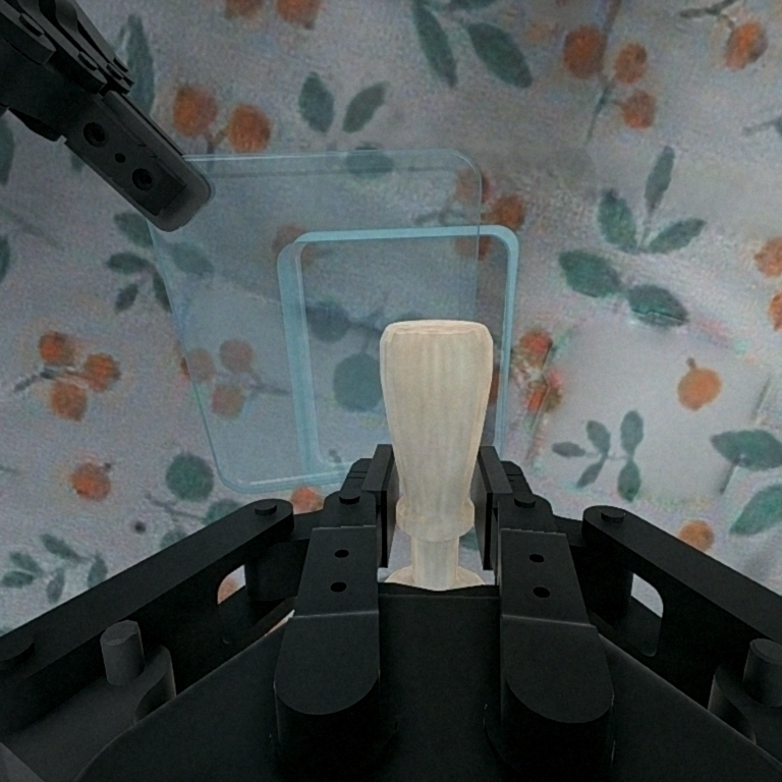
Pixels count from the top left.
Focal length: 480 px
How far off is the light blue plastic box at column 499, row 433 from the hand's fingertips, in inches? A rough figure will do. 6 inches
